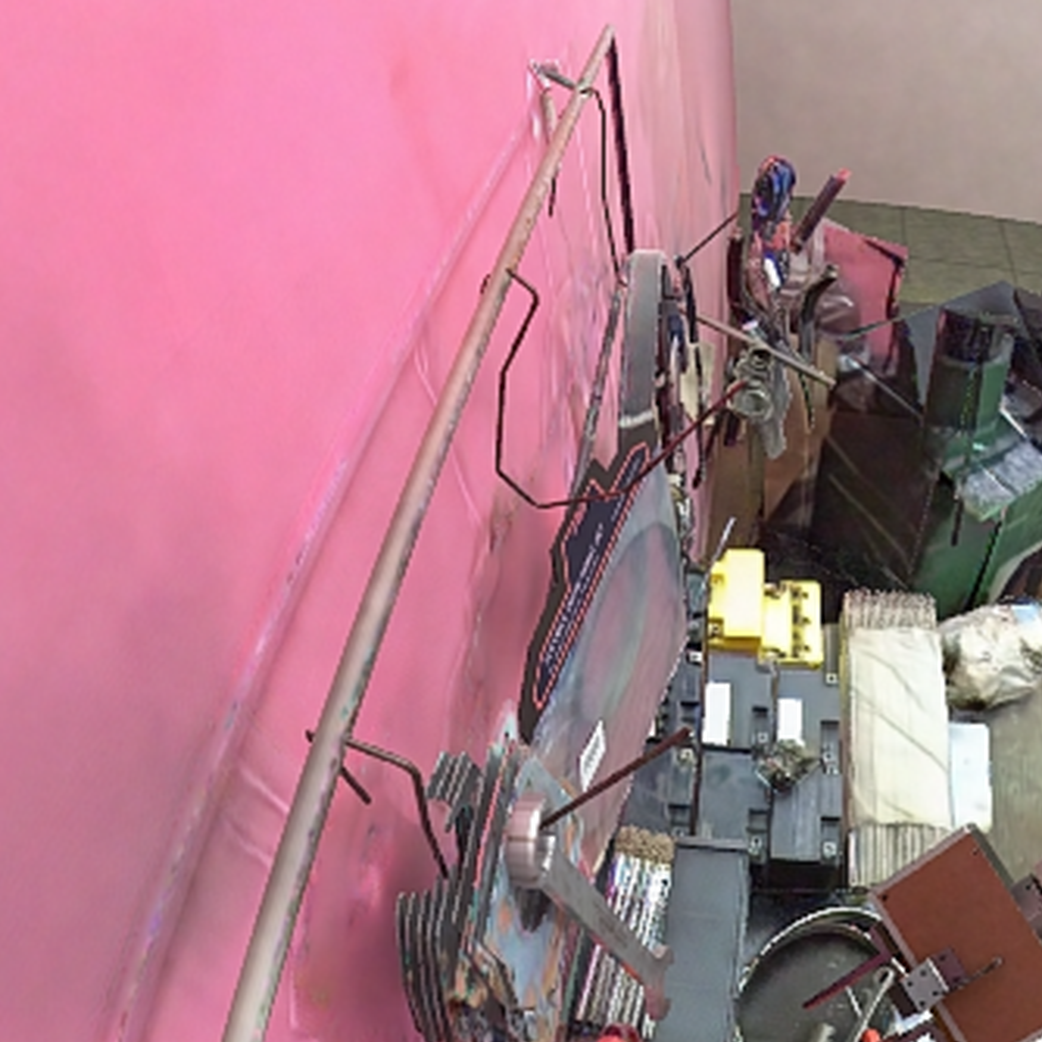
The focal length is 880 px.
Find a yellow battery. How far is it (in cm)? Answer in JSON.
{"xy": [731, 625], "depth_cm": 89.7}
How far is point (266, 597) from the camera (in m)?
0.255
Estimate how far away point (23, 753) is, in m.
0.158
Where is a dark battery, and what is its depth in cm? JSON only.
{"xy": [809, 709], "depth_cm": 85.7}
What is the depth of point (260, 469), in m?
0.246
